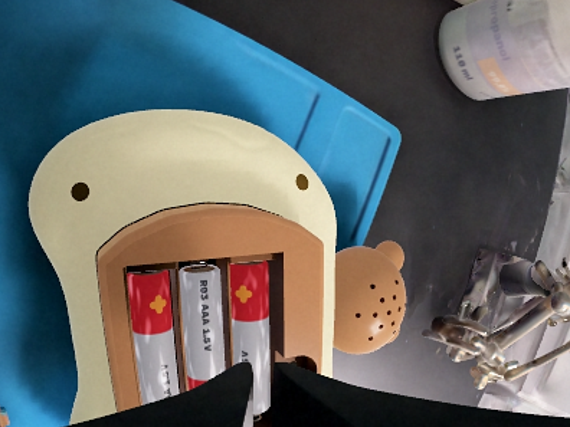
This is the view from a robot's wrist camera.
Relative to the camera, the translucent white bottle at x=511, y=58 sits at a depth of 14.4cm.
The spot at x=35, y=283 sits 11.5cm from the camera.
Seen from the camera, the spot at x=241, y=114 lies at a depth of 14.0cm.
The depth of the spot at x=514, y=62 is 14.4cm.
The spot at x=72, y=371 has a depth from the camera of 12.2cm.
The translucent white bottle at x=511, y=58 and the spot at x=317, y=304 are 13.0cm apart.
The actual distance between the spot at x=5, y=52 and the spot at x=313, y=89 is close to 11.2cm.
